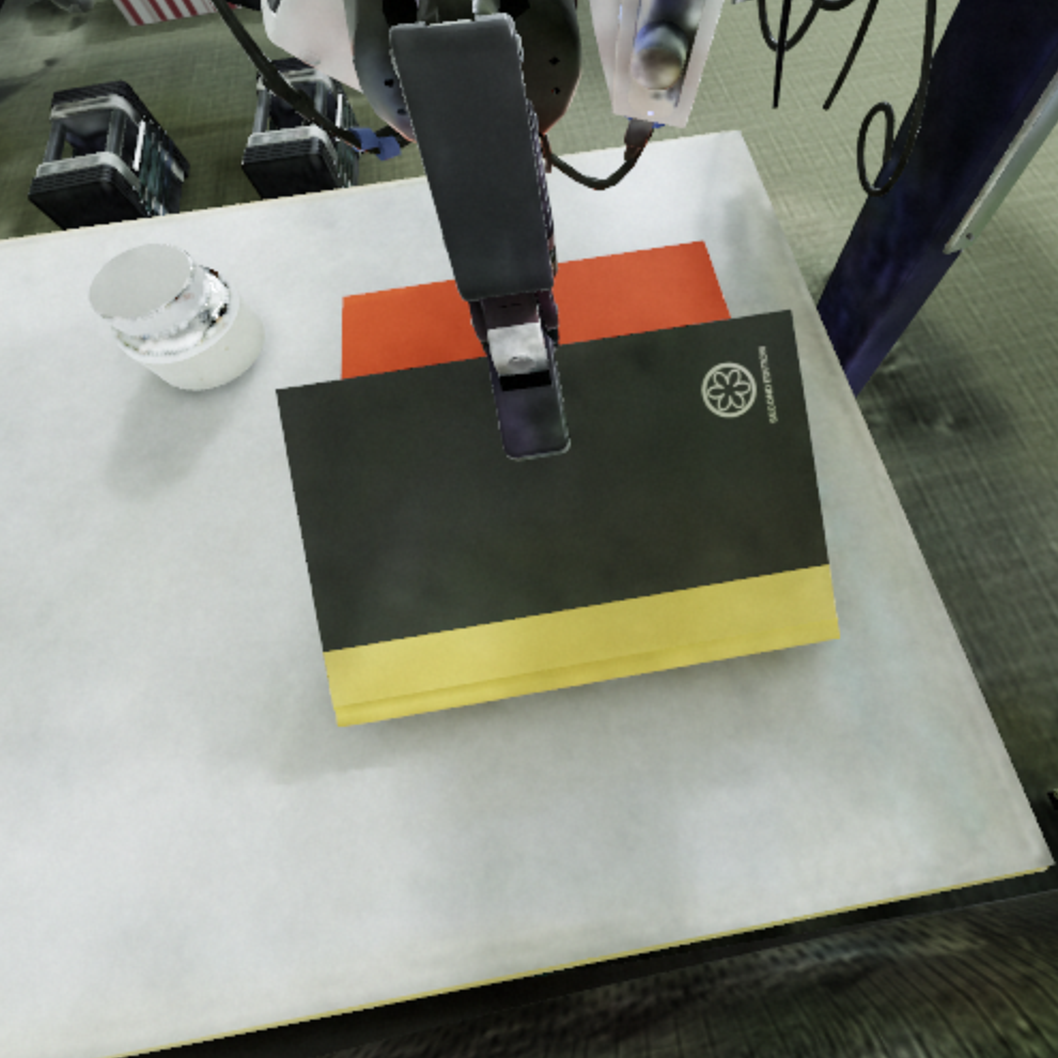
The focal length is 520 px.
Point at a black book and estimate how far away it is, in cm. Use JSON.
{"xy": [411, 569], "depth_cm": 24.0}
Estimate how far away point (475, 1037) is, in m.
0.34
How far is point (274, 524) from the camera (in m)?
0.33
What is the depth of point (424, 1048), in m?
0.35
